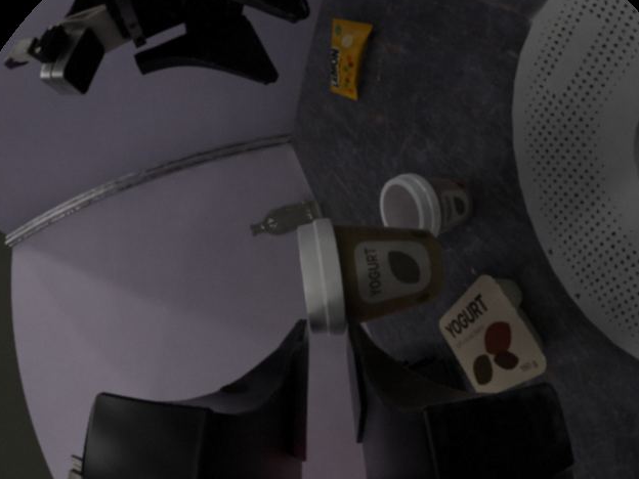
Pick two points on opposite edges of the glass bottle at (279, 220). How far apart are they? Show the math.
Actual size ≈ 16.2 cm
Edge pixels: (250, 229), (320, 209)
Size in pixels = √((320 − 250)² + (229 − 209)²) = 73 px
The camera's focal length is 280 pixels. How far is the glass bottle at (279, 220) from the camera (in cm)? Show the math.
Depth = focal length × actual size / size in pixels = 280 × 16.2 / 73 = 62.1 cm
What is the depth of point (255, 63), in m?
0.165
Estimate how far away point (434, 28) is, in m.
0.183
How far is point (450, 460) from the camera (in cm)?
2.5
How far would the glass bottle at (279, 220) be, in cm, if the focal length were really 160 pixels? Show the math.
Depth = focal length × actual size / size in pixels = 160 × 16.2 / 73 = 35.5 cm
